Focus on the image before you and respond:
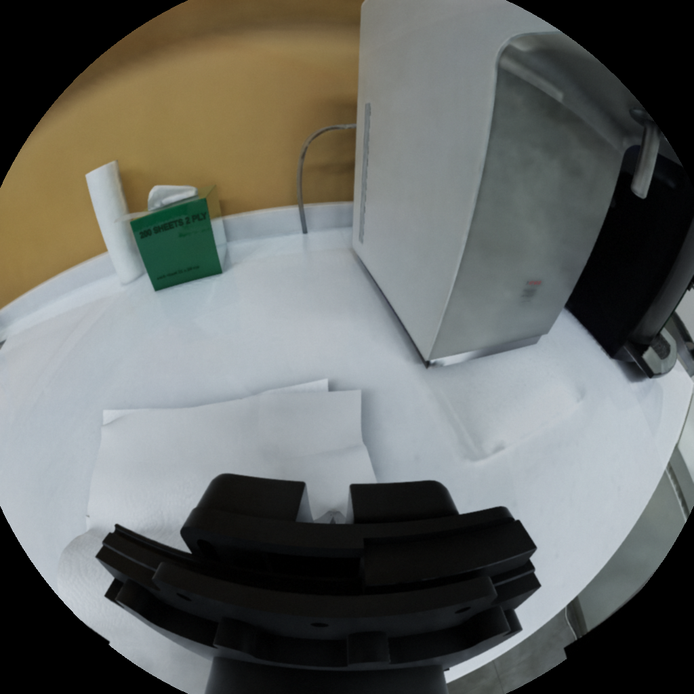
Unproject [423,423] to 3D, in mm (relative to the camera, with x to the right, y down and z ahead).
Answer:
(60, 60, 194)

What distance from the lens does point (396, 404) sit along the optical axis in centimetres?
20.6

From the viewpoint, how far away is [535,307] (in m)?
0.204

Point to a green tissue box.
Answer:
(181, 249)

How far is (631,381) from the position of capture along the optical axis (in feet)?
0.712

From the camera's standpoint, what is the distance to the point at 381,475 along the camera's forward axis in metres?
0.165

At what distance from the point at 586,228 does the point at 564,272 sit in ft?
0.160

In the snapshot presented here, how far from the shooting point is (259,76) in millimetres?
241

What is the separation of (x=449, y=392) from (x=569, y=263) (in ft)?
0.554

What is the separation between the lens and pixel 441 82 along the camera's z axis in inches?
3.88

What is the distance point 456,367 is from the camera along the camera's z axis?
9.23 inches

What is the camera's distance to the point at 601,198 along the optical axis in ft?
0.402

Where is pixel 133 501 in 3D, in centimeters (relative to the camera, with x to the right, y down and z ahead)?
(-14.7, 10.6, 11.6)

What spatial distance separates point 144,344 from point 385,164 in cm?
32.6

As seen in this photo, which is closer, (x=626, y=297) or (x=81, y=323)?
(x=626, y=297)

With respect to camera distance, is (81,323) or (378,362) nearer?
(378,362)

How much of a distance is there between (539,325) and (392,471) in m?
0.214

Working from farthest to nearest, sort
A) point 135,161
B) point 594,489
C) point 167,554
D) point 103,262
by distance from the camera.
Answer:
point 103,262 → point 135,161 → point 594,489 → point 167,554
